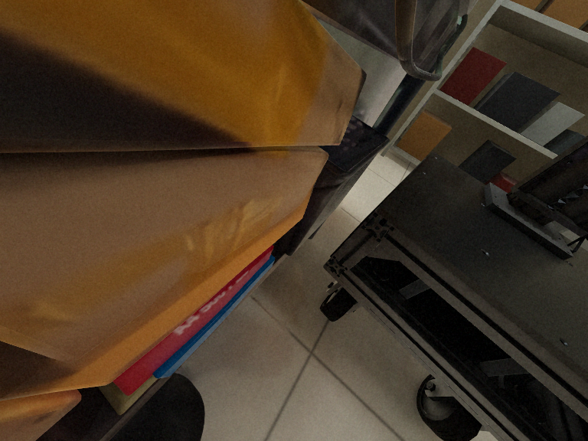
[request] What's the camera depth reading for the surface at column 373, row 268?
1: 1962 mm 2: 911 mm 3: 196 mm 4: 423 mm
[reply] 4
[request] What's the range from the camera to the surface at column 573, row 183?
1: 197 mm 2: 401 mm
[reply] 2
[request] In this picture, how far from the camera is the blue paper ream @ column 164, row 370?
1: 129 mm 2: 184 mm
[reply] 2
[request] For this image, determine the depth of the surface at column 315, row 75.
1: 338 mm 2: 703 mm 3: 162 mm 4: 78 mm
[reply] 4
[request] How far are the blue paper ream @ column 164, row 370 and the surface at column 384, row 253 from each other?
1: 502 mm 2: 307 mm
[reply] 2
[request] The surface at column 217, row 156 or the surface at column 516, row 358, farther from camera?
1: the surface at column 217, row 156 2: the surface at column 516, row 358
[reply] 2
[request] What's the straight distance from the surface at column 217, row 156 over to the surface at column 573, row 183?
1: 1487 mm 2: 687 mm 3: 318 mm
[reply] 2
